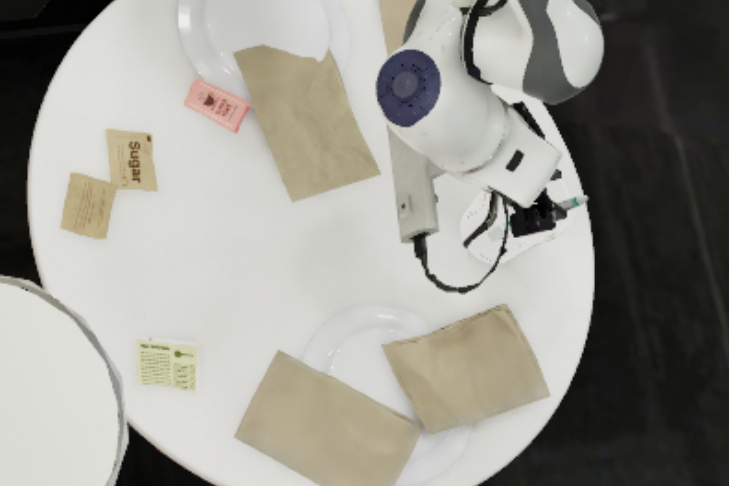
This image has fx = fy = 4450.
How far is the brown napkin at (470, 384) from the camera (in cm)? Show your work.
True size ≈ 10.3 cm
Edge pixels: (450, 324), (482, 419)
Size in pixels = sqrt((482 - 450)^2 + (419 - 324)^2) = 100 px
Depth = focal length * true size / size in pixels = 4450 * 10.3 / 100 = 458.4 cm
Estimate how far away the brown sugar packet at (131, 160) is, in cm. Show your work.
True size ≈ 6.1 cm
Edge pixels: (128, 130), (134, 189)
Size in pixels = sqrt((134 - 128)^2 + (189 - 130)^2) = 59 px
Depth = focal length * true size / size in pixels = 4450 * 6.1 / 59 = 460.1 cm
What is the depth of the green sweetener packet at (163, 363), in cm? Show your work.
True size ≈ 6.2 cm
Edge pixels: (136, 361), (198, 366)
Size in pixels = sqrt((198 - 136)^2 + (366 - 361)^2) = 62 px
Depth = focal length * true size / size in pixels = 4450 * 6.2 / 62 = 445.0 cm
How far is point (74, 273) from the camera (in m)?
4.314
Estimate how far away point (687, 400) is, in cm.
538.7
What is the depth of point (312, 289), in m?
4.414
